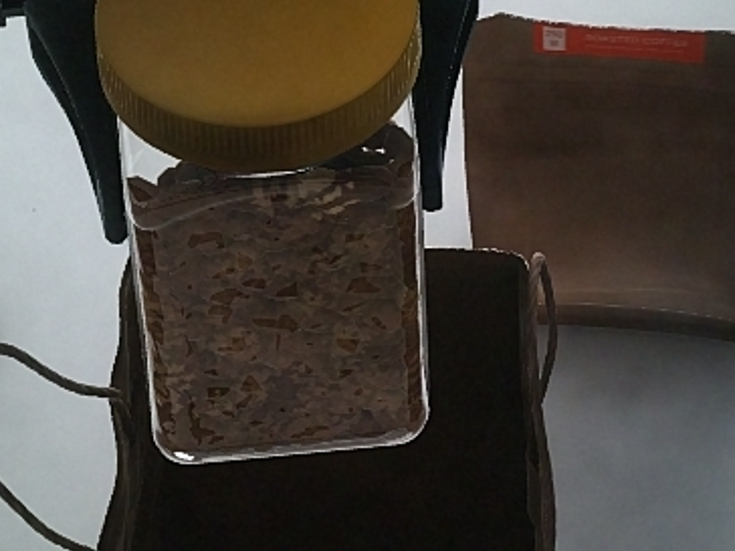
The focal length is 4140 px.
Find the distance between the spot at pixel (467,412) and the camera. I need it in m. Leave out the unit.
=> 1.40
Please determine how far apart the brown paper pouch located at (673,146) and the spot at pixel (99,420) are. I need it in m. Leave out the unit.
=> 0.26
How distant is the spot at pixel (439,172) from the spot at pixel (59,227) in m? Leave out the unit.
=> 0.50
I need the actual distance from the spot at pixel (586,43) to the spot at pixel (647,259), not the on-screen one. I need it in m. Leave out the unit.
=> 0.10
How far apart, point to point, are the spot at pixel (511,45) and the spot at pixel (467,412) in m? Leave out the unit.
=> 0.19
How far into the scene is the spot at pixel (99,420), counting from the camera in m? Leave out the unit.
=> 1.63
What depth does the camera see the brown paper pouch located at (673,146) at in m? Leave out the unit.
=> 1.55
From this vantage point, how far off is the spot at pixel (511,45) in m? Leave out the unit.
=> 1.54
